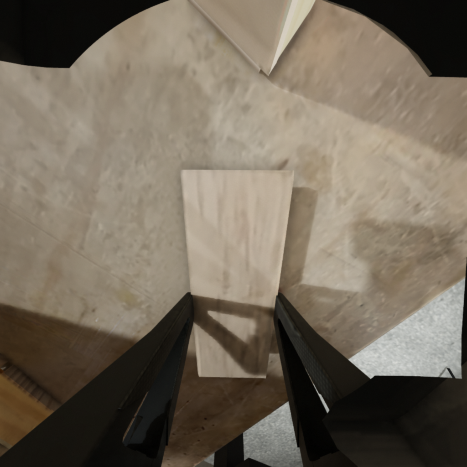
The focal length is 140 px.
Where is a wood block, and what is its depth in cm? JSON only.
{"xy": [217, 224], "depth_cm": 7.7}
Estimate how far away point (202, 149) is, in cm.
8.9
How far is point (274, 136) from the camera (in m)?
0.087
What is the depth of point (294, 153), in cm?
9.0
